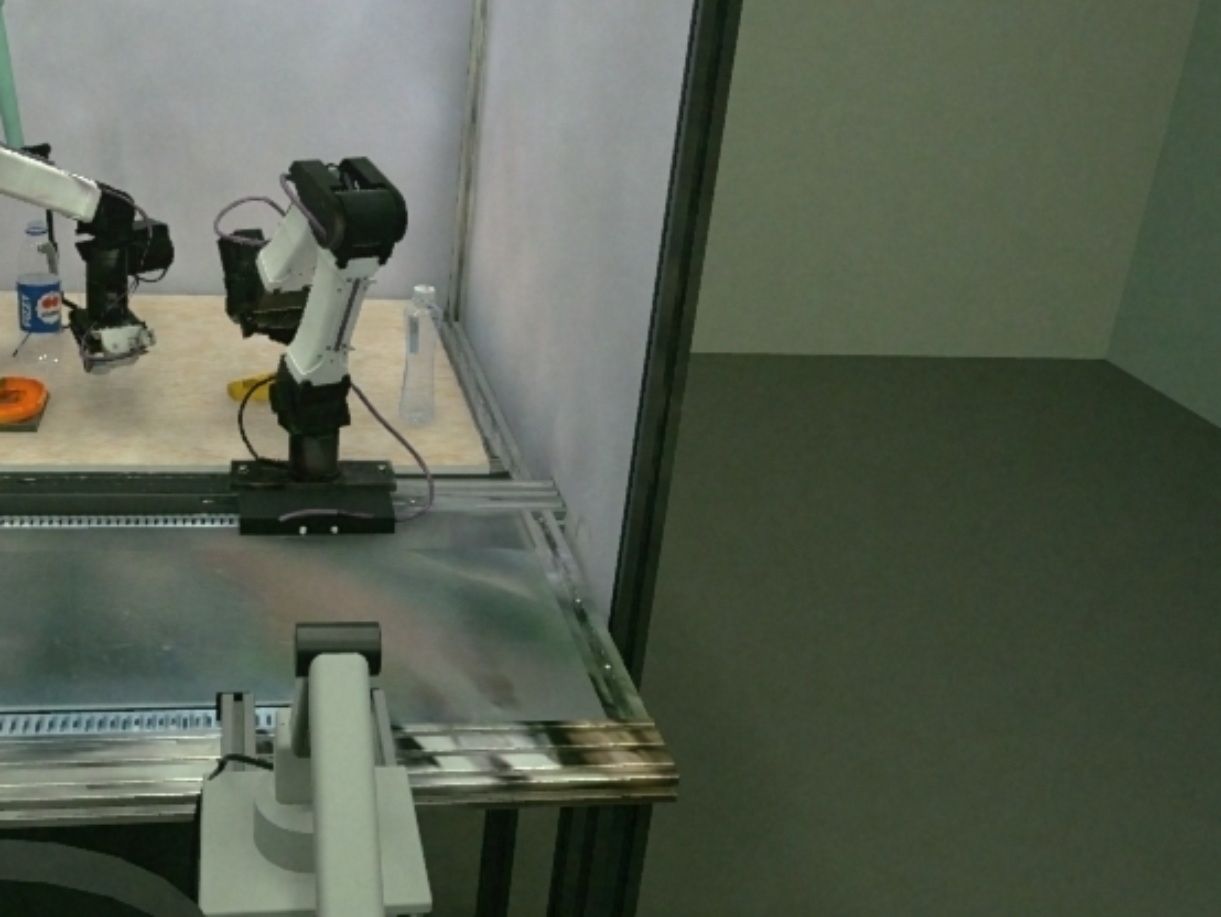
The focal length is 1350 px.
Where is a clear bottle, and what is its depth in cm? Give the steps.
Pixel: (40, 305)
Edges: (36, 220), (41, 370)
Size in pixels = sqrt((41 - 36)**2 + (370 - 220)**2) = 150 px
True size ~ 22.2 cm
Distance from the camera = focal length * true size / size in pixels = 1350 * 22.2 / 150 = 199.8 cm
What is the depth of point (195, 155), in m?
2.30
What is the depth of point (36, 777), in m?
1.16
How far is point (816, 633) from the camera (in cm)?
292.7
